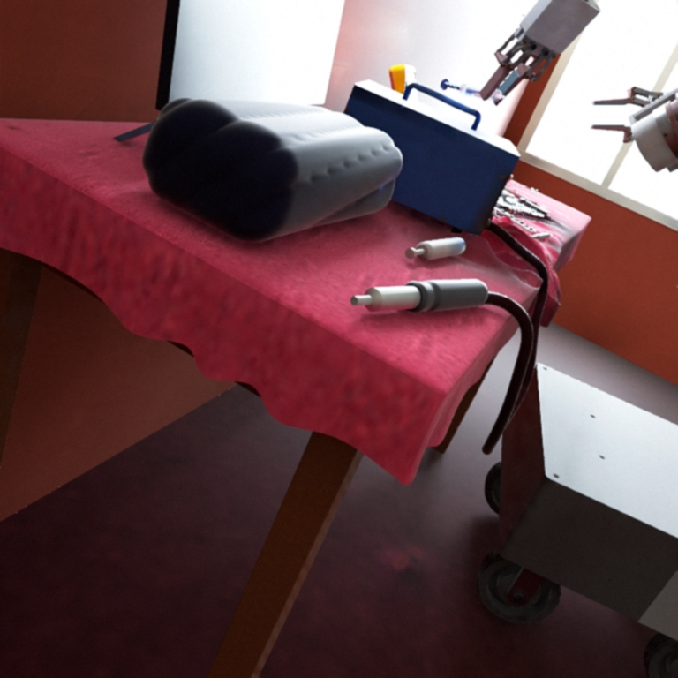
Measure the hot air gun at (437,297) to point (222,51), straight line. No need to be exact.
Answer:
approx. 38 centimeters
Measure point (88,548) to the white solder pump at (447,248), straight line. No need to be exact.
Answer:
approx. 84 centimeters
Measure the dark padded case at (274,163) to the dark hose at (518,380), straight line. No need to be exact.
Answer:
approx. 38 centimeters
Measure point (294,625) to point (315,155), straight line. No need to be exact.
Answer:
approx. 92 centimeters
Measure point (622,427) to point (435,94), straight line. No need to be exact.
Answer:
approx. 94 centimeters
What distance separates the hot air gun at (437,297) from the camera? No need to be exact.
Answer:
approx. 67 centimeters
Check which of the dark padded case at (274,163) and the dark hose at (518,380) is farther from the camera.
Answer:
the dark hose
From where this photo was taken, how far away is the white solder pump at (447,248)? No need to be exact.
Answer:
approx. 86 centimeters
